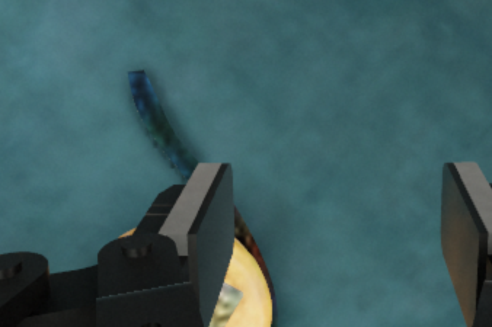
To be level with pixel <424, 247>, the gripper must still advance 12.0 cm.
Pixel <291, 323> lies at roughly 26.6 cm from the camera.
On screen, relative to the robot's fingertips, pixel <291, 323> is lower.
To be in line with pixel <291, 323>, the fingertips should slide 1.8 cm to the left.
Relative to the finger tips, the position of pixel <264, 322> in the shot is lower.
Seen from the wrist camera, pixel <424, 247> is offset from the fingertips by 3.6 cm to the right.
